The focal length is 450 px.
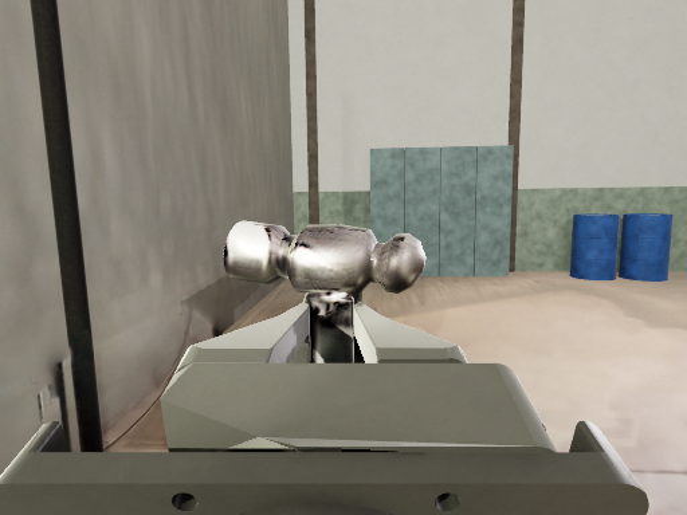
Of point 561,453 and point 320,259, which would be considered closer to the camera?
point 561,453

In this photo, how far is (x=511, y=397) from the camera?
0.081 meters

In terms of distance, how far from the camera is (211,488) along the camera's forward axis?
67 mm

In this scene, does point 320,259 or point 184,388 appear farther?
point 320,259

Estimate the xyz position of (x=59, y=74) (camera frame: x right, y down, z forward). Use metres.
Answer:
(-0.814, -0.525, 1.282)

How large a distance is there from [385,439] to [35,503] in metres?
0.055

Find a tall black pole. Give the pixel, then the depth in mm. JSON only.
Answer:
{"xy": [69, 201], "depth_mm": 1321}

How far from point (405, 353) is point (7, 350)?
205.3 cm

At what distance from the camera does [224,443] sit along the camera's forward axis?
0.272ft

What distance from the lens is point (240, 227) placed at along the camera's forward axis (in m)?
0.162

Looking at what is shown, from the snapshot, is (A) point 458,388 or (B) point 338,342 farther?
(B) point 338,342

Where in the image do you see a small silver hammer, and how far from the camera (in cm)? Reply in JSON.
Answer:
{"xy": [328, 280], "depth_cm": 14.8}

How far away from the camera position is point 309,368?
9.0 cm

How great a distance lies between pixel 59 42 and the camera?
128.2 centimetres

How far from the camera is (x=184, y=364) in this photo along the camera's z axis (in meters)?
0.092

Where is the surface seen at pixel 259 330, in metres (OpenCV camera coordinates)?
(-0.021, 0.019, 0.114)

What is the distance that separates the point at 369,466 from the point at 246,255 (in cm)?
10.0

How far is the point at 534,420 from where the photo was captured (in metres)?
0.077

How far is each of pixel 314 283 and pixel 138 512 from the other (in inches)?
3.53
